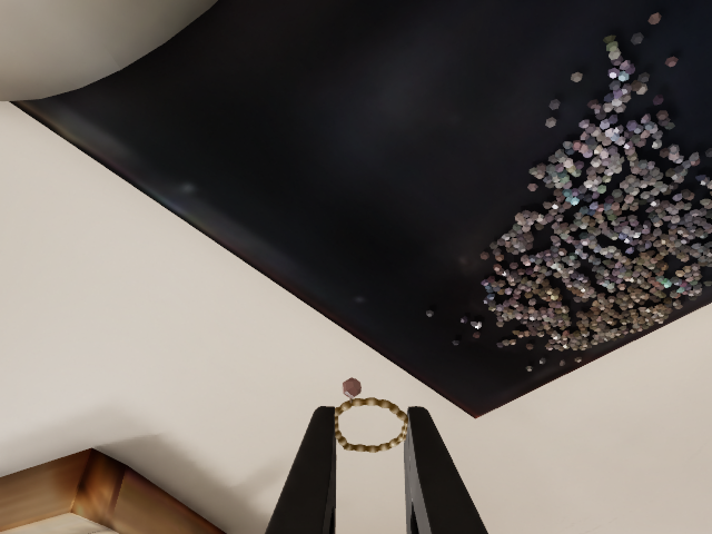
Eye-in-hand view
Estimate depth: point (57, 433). 184 millimeters
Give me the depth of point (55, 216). 124 millimeters
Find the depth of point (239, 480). 208 millimeters
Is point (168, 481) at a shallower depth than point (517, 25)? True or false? false
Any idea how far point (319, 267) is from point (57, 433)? 113 millimeters
